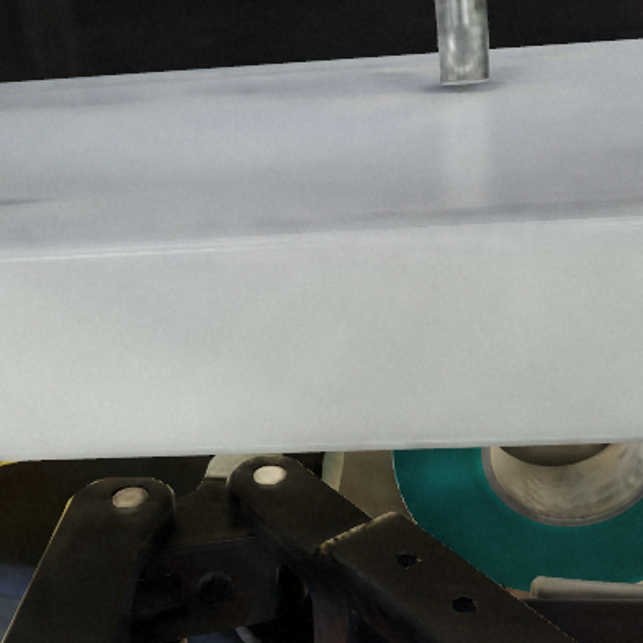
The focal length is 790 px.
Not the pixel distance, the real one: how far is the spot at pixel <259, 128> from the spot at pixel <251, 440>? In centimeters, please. ~4.7 centimeters
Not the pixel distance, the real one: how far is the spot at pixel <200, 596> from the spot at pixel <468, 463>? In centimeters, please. ~6.5 centimeters
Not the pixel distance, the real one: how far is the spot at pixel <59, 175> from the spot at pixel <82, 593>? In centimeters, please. ~4.7 centimeters
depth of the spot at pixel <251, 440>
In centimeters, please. ~6.3 centimeters
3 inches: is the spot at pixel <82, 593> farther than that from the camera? yes
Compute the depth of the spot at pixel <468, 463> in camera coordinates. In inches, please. ~6.2 inches
